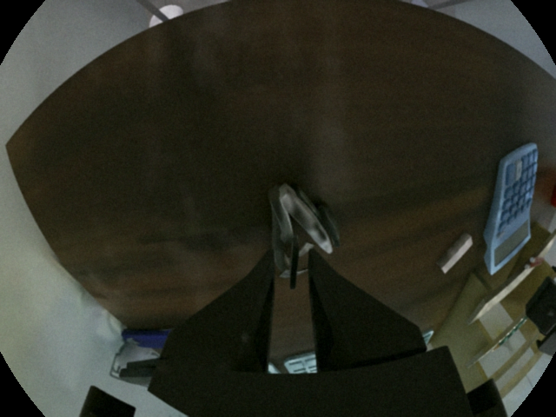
**From the camera, how far is pixel column 229, row 36? Roughly is fine.**
3 inches.

**Depth of the blue calculator @ column 504, row 244 from the viewer? Roughly is fine.**
7 inches.

**i need the depth for pixel column 111, row 90
Roughly is fine.**
3 inches.

**How far is pixel column 229, row 36 away from the white eraser @ column 447, row 265? Roughly is fine.**
11 inches.

**Okay, pixel column 181, row 113 versus the white eraser @ column 447, row 265: which one's closer to the camera?**
Pixel column 181, row 113.

**I need to know: is pixel column 187, row 61 nearer the camera than pixel column 479, row 135 is? (Y/N)**
Y.

